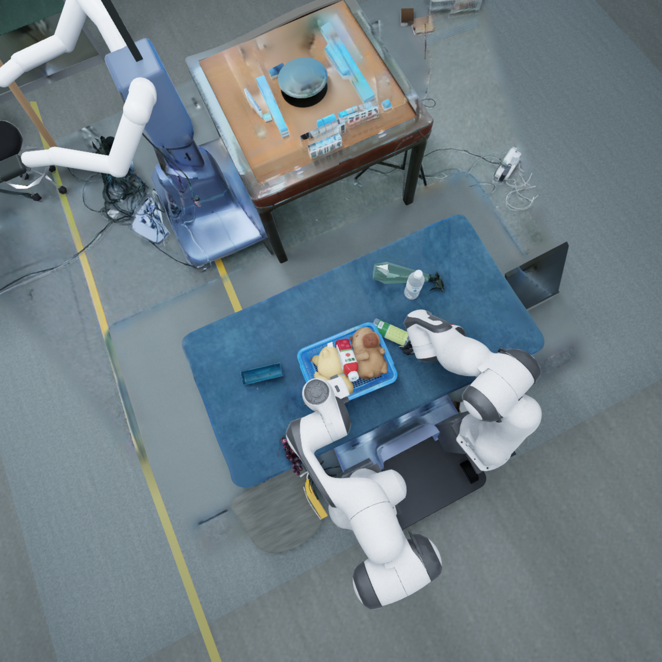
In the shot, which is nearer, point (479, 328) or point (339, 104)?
point (479, 328)

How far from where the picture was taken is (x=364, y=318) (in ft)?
6.086

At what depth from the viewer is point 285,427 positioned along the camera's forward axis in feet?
5.767

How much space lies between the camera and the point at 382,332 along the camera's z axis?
178.1cm

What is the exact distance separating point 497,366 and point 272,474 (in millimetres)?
1024

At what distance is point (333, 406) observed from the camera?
1150mm

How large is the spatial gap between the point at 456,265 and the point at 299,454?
1.172 m

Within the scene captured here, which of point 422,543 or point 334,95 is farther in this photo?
point 334,95

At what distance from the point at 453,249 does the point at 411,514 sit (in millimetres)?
1386

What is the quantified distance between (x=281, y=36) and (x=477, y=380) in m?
2.144

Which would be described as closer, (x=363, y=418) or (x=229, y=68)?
(x=363, y=418)

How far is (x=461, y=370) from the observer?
115.5 centimetres

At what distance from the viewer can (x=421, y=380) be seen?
177.5cm

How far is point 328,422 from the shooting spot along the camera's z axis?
3.755ft

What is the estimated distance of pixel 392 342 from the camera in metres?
1.822

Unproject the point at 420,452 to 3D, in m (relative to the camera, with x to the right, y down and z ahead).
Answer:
(0.487, 0.665, 2.332)

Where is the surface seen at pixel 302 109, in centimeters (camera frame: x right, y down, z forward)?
(-14.1, -111.1, 214.3)
